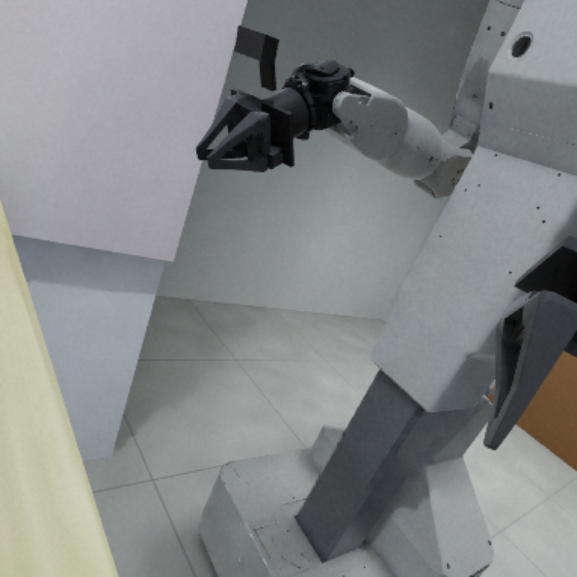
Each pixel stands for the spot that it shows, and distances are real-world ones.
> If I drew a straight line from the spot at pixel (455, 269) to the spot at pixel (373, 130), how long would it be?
24.5 centimetres
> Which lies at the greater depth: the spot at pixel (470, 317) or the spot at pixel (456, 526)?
the spot at pixel (456, 526)
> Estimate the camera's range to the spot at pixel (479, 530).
84.8 centimetres
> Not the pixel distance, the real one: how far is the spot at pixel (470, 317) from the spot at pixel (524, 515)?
159.3 centimetres
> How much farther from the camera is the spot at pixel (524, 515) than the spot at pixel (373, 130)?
96.6 centimetres
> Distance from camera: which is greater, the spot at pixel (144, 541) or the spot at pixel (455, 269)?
the spot at pixel (144, 541)
